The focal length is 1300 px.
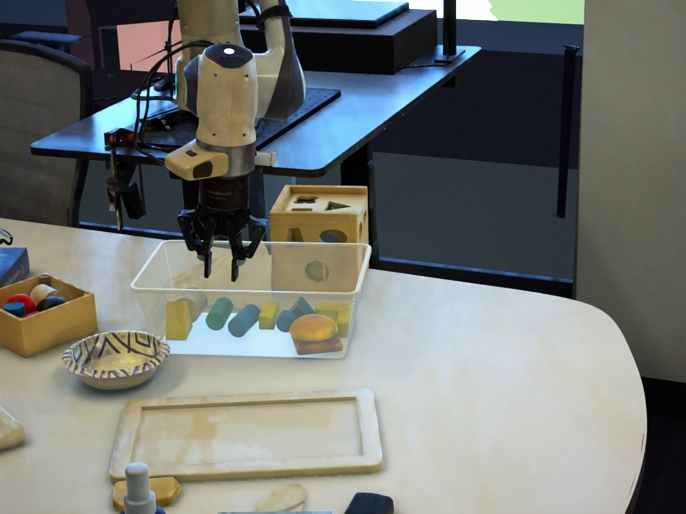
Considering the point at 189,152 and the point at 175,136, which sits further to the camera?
the point at 175,136

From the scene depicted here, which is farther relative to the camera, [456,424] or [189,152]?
[189,152]

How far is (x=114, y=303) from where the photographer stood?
210.7cm

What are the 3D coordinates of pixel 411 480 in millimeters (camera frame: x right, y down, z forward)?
(83, 271, 1575)

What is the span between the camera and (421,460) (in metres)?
1.618

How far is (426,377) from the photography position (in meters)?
1.830

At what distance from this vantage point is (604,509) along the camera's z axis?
4.932 ft

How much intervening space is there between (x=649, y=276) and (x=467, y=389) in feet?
4.820

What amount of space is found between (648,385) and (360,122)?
1.175 meters

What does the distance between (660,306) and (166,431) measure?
1776mm

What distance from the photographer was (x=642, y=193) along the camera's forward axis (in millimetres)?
3075

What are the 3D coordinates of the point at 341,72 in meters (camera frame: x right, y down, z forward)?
(-0.004, -0.414, 2.913)

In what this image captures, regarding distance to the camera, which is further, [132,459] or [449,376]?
[449,376]

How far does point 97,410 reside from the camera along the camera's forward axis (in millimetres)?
1765

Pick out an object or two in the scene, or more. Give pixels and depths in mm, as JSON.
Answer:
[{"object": "shallow rectangular tray", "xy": [165, 444], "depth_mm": 1661}, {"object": "wooden shape sorter cube", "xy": [324, 218], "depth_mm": 2058}]

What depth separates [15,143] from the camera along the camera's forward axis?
2.751 meters

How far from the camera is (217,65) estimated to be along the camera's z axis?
1.833 meters

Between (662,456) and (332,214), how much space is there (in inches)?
54.52
